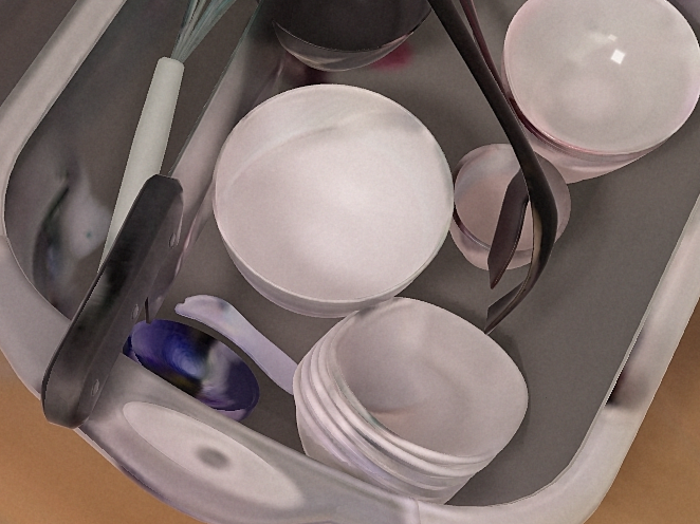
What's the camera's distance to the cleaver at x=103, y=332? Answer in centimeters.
72.3 cm.
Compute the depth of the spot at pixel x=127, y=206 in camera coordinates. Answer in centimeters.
86.0 cm.
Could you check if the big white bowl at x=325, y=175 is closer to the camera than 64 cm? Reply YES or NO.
NO.
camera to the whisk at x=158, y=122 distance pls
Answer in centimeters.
85.9 cm.
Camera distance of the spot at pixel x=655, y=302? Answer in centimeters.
79.7 cm.
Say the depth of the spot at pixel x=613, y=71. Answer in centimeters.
89.8 cm.
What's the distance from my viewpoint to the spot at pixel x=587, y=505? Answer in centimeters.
75.5 cm.
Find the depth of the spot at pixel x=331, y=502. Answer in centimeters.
74.0 cm.
